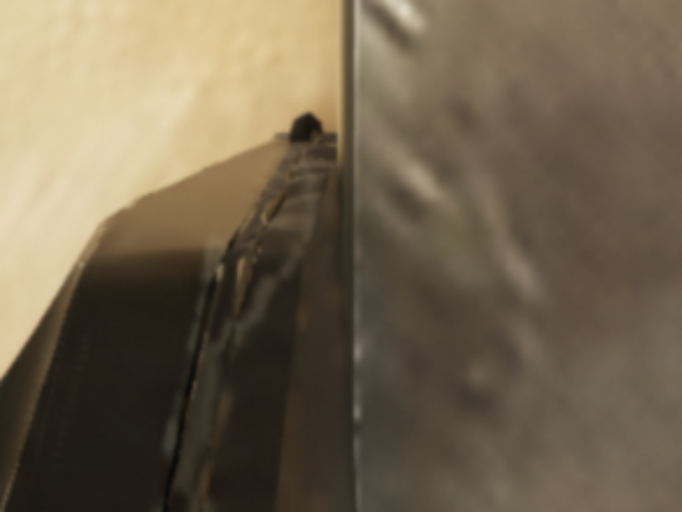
I'd like the distance from the camera to the spot at column 180, row 306. Use millimeters.
Close to 72 mm.
Is the spot at column 671, row 233 nearer the camera than the spot at column 175, row 503 is?
No.
Of the two, the spot at column 590, row 5 and the spot at column 82, row 510, which is closest to the camera?
The spot at column 82, row 510 sits closer.
What's the distance from my viewpoint to the spot at column 592, row 161? Use millimeters.
91 mm from the camera.
Find the depth of the spot at column 522, row 352. Use millimeters.
About 92 mm from the camera.
Taking depth into account, what's the distance between the spot at column 175, row 503 and the spot at column 82, row 510? Use millimeters.
Close to 3 mm.
